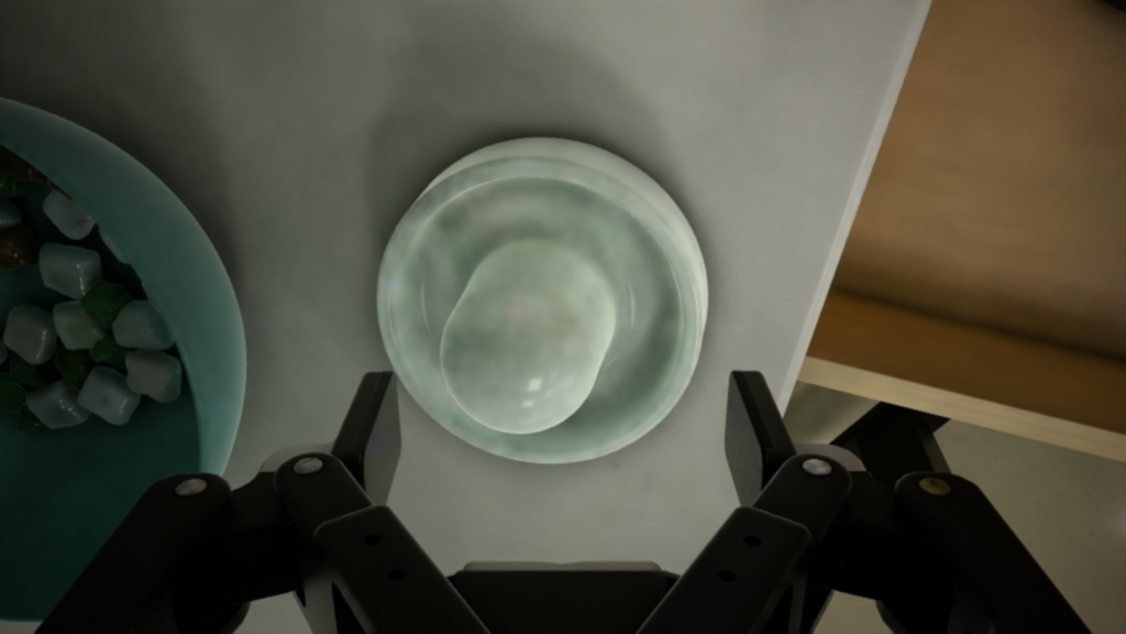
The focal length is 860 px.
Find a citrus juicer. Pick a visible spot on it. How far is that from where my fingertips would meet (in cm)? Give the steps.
Where the fingertips would meet: pixel (563, 391), depth ≈ 20.3 cm
Citrus juicer: pixel (610, 296), depth ≈ 25.3 cm
Ahead = object depth − fingertip depth = 25.3 − 20.3 = 5.0 cm
Right of the fingertips ≈ 1.4 cm
Down from the fingertips ≈ -2.4 cm
Straight-line distance = √(ahead² + right² + down²) = √(5.0² + 1.4² + (-2.4)²) = 5.7 cm
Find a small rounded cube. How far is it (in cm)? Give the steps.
Location: (131, 316)
Opposite edges: (94, 285), (161, 349)
Size in pixels = √((161 − 94)² + (349 − 285)²) = 93 px
Real size ≈ 3.0 cm
Depth = focal length × real size ÷ size in pixels = 860 × 3.0 ÷ 93 = 27.7 cm
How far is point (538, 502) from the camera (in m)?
0.307
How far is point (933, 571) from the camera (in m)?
0.141
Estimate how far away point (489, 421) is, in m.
0.223
